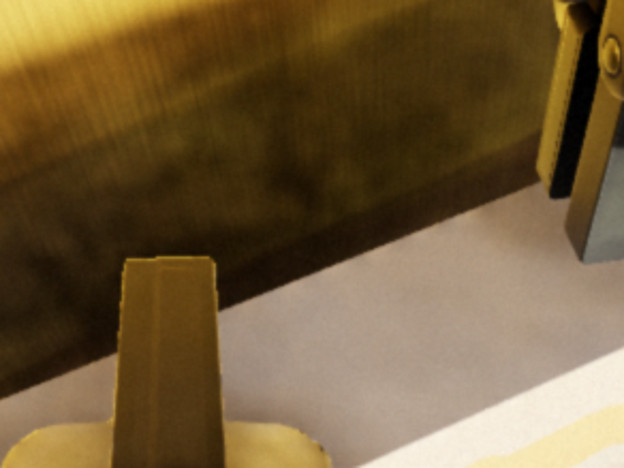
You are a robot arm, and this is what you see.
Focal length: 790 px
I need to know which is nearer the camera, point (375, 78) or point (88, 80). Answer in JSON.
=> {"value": "point (88, 80)"}
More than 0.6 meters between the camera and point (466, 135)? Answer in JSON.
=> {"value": false}
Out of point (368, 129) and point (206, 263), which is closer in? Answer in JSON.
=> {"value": "point (206, 263)"}
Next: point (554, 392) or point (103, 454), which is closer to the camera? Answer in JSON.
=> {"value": "point (103, 454)"}
